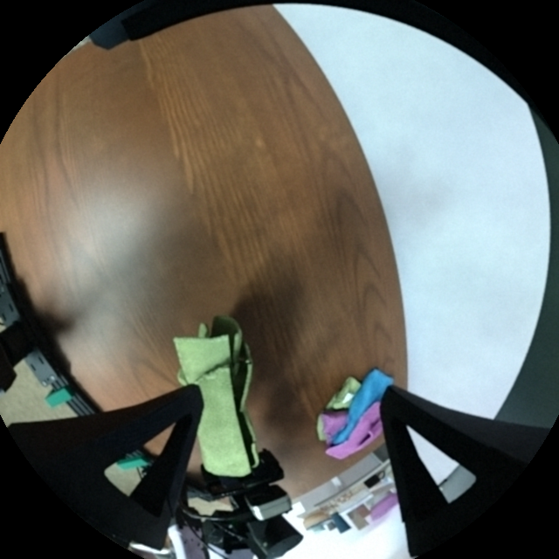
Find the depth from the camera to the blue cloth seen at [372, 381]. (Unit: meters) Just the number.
0.476
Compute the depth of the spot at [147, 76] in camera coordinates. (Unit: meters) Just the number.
0.199
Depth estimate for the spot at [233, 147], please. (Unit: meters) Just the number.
0.288
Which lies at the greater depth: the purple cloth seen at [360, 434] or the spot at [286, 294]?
purple cloth seen at [360, 434]
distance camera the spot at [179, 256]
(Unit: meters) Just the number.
0.294
